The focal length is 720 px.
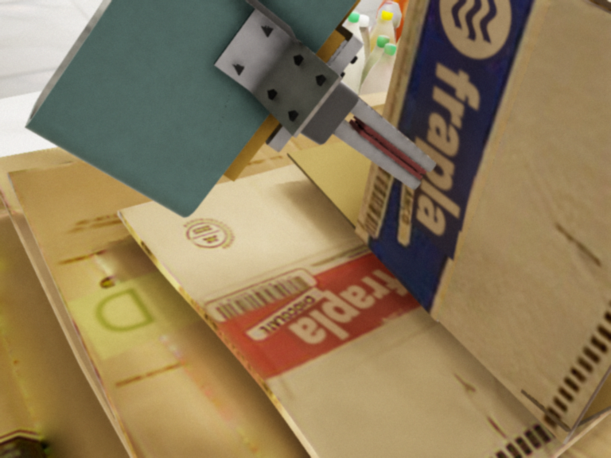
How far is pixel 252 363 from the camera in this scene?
0.370 metres

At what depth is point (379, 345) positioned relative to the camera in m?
0.394

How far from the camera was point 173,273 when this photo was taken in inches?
16.46

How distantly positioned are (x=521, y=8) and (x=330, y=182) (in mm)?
208

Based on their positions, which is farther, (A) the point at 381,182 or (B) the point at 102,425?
(B) the point at 102,425

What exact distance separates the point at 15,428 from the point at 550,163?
345mm

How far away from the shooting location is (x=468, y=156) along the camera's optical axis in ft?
1.128

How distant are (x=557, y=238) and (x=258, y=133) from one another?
136mm

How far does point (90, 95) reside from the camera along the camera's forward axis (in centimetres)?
27.1

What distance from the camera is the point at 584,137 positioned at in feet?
0.941

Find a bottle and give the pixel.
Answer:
(387, 5)

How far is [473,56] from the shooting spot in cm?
32.6

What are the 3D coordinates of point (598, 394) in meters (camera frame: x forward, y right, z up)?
(0.353, 0.144, -0.081)

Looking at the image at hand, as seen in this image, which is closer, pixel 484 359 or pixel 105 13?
pixel 105 13

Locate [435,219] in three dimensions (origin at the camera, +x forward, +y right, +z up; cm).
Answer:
(37.5, 6.8, 0.5)

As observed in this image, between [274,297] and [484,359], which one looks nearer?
[484,359]

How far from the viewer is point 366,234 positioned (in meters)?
0.435

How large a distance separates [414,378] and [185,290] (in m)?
0.135
